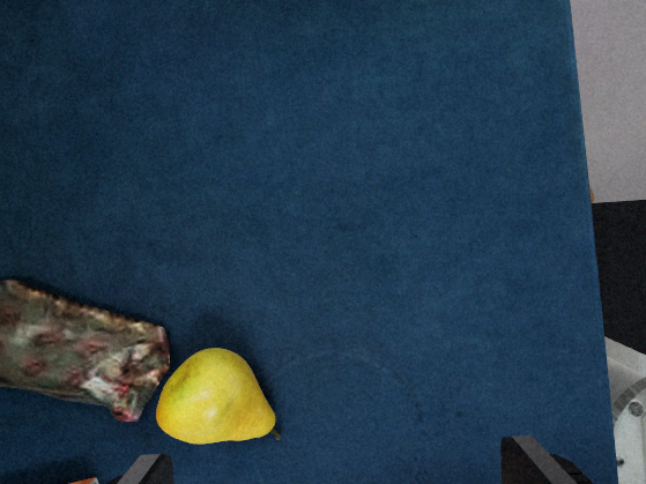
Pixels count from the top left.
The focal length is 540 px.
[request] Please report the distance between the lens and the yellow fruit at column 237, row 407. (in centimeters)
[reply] 40.6
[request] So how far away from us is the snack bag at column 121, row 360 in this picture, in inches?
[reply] 17.6
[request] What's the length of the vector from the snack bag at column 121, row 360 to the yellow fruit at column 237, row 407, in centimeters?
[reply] 11.1
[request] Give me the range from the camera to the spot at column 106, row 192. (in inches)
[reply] 18.4
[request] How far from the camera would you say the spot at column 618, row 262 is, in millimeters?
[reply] 517
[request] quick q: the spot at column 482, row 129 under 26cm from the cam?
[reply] no
